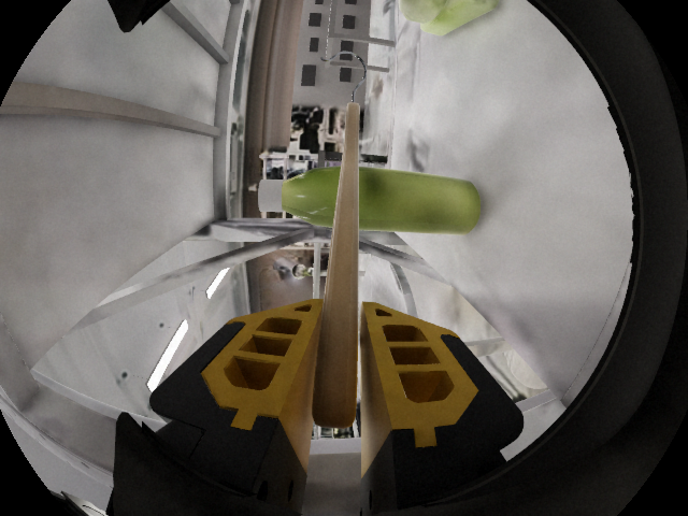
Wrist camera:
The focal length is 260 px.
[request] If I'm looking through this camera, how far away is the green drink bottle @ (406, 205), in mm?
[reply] It's about 227 mm away.
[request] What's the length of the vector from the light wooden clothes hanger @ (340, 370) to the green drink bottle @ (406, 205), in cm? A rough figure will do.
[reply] I'd say 19 cm.
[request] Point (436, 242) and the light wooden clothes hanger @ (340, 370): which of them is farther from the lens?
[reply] The more distant is point (436, 242).
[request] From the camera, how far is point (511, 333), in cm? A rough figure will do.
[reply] 19 cm or so.
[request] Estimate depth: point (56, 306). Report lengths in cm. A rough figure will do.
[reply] Roughly 12 cm.
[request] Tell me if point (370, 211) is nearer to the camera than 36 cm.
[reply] Yep.
